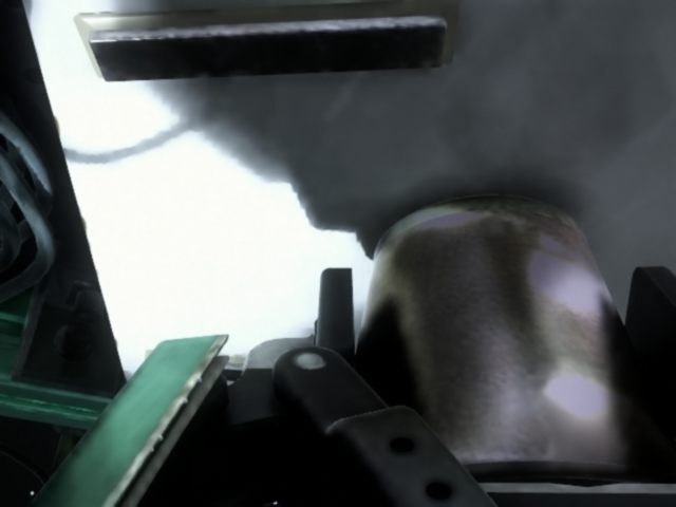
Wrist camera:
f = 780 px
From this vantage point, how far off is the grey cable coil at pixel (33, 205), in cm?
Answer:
22.1 cm
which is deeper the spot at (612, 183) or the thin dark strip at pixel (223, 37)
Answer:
The spot at (612, 183)
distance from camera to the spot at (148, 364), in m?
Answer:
0.113 m
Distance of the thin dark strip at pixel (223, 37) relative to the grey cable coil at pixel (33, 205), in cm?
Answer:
12.1 cm
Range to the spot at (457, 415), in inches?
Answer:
5.1 in
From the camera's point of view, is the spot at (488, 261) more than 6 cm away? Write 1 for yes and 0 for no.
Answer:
1
